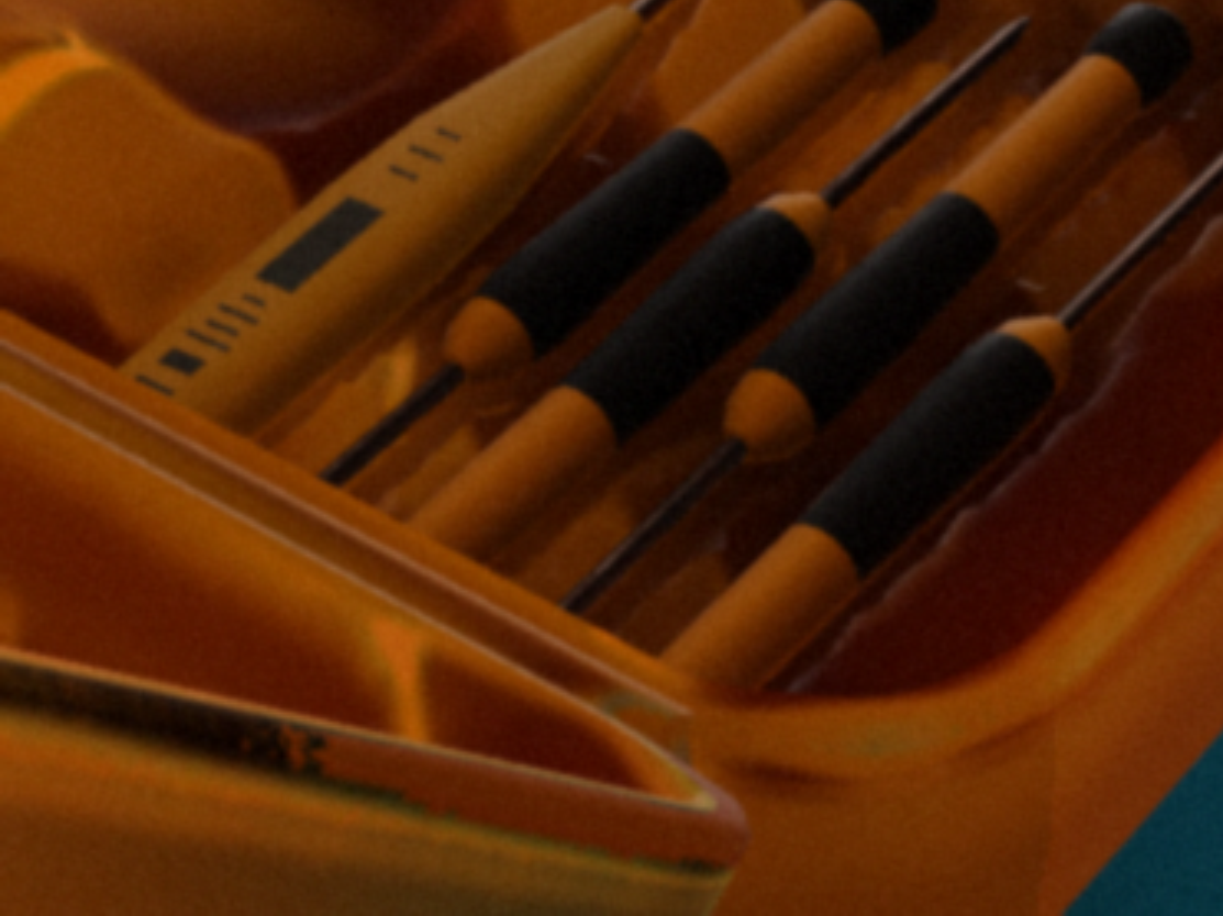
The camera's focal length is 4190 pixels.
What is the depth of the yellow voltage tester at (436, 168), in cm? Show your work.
Real size: about 1.5 cm
Endpoints: (402, 128), (490, 230)
Size in the image = sqrt((490 - 402)^2 + (230 - 128)^2) = 135 px
Depth = focal length * real size / size in the image = 4190 * 1.5 / 135 = 46.6 cm
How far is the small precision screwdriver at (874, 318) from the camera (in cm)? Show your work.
Real size: about 1.0 cm
Endpoints: (837, 281), (906, 350)
Size in the image = sqrt((906 - 837)^2 + (350 - 281)^2) = 98 px
Depth = focal length * real size / size in the image = 4190 * 1.0 / 98 = 42.8 cm
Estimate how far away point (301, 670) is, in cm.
37.0
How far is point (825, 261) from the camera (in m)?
0.471
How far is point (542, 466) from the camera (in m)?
0.435
